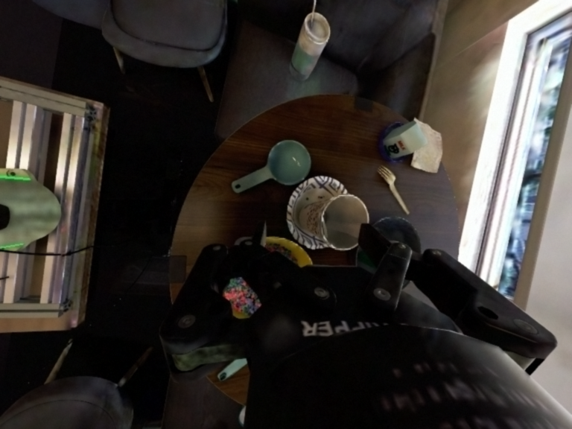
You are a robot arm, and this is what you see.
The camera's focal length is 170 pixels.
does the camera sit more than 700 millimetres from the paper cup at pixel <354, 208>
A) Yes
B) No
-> B)
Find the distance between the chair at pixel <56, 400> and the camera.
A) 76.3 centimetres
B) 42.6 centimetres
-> A)
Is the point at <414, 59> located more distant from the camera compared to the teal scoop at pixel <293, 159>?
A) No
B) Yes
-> B)
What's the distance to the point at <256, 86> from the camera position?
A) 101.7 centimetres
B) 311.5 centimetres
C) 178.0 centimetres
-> A)
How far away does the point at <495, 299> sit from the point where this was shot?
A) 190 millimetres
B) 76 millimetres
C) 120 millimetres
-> B)
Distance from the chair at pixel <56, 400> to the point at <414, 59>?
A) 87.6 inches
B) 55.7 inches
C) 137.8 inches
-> A)
